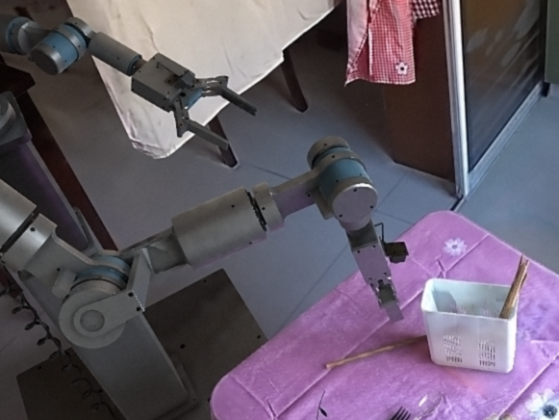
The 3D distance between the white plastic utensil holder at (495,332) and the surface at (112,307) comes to 2.0 feet.
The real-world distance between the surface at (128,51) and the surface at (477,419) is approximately 2.9 feet.
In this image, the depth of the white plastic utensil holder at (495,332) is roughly 3.7 feet.
